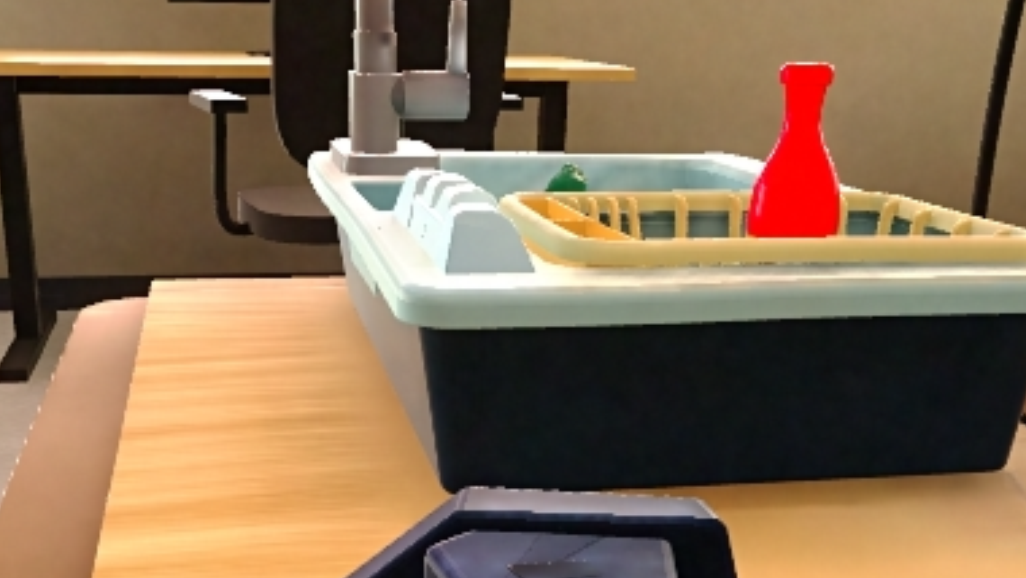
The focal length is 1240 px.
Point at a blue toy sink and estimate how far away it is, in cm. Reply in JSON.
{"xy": [892, 376], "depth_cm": 45.3}
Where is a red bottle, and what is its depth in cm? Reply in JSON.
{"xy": [784, 206], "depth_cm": 44.7}
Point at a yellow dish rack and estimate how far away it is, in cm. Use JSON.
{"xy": [554, 214], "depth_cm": 52.1}
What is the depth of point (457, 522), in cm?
24.6
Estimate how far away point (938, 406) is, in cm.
46.3
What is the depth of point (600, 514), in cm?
24.3
